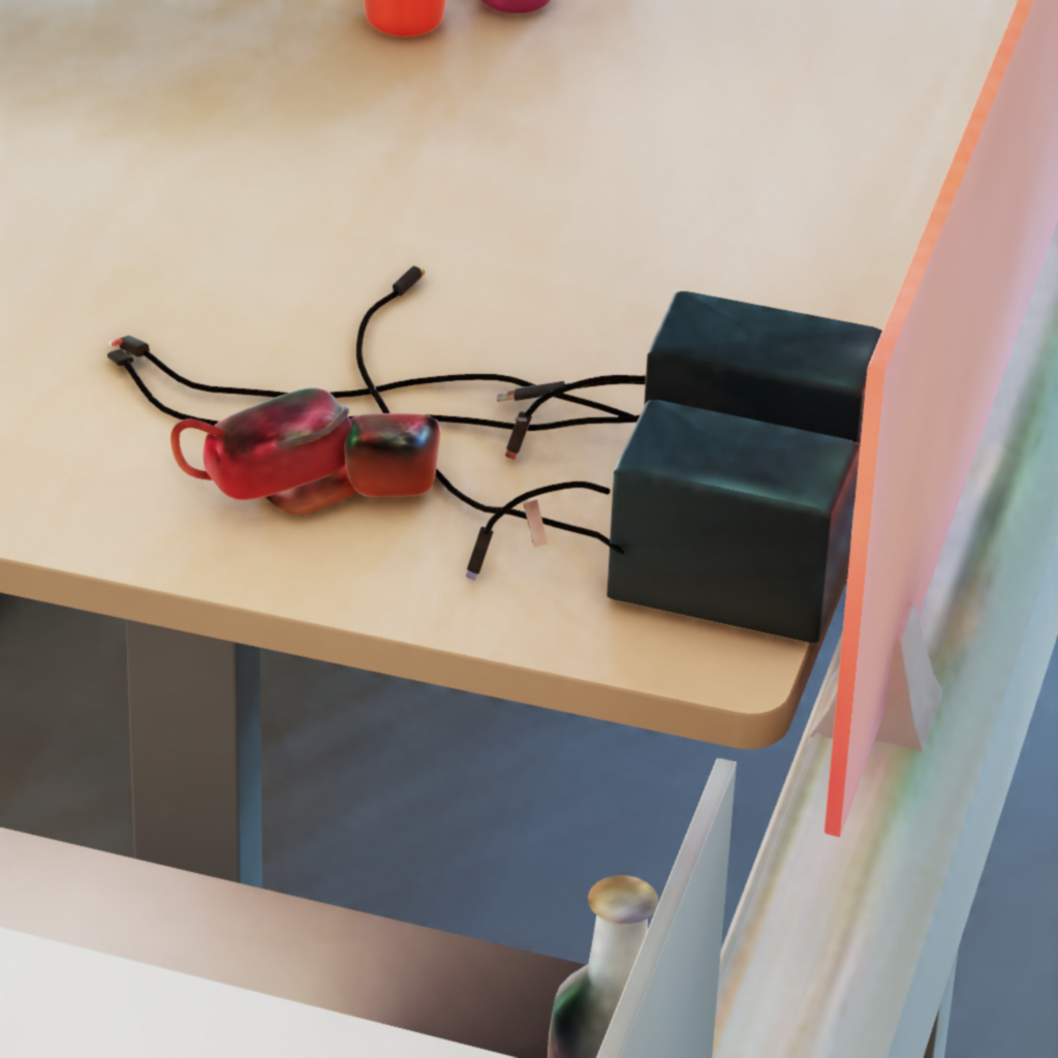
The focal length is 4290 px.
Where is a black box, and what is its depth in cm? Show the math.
Location: (726, 489)
Opposite edges: (709, 620), (751, 419)
Apparent span = √((751 - 709)² + (620 - 419)²) = 205 px
Actual span ≈ 12.2 cm
Distance = focal length × actual span / apparent span = 4290 × 12.2 / 205 = 255.3 cm
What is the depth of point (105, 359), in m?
2.750
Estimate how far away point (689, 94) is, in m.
3.016
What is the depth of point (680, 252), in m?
2.864
